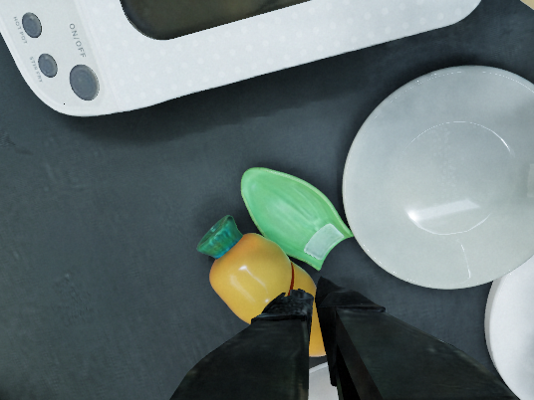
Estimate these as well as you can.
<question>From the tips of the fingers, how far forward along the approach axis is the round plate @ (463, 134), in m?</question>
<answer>0.095 m</answer>
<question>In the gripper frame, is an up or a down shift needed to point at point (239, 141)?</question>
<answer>Up</answer>
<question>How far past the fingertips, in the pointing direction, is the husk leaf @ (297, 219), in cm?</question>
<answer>8.9 cm</answer>
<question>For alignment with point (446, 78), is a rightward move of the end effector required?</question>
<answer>Yep</answer>
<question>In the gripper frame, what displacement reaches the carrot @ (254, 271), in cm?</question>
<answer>2.1 cm left, 3.1 cm down and 5.5 cm forward</answer>
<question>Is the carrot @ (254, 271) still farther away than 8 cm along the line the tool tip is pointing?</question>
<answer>Nope</answer>
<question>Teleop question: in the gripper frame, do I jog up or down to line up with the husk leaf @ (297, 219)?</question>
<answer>Down</answer>
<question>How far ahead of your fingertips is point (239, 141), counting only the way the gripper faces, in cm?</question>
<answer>9.9 cm</answer>
